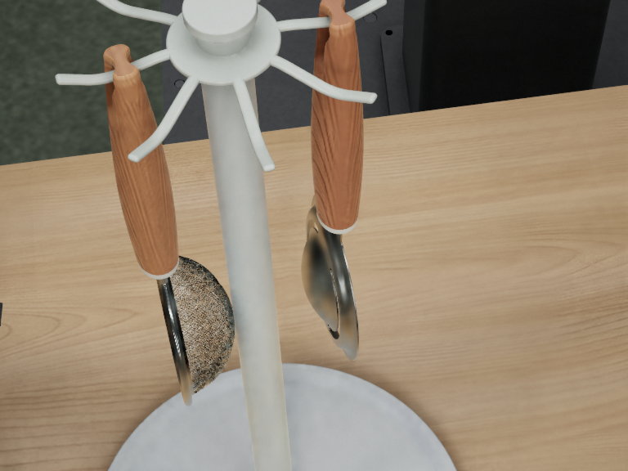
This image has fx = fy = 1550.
The distance of the mesh strainer near [125, 96] from the brown-handled kitchen utensil near [334, 190] is about 109 millimetres.
The depth at the mesh strainer near [125, 96] is 514 millimetres.
Out of the brown-handled kitchen utensil near [334, 190] and point [410, 418], closest to the camera is the brown-handled kitchen utensil near [334, 190].
The image puts point [240, 321] at a depth of 657 millimetres.
Point [17, 132] appears at a camera distance of 1865 millimetres.
How much farther point [11, 115] is than point [558, 265] from the camera: 923 millimetres.
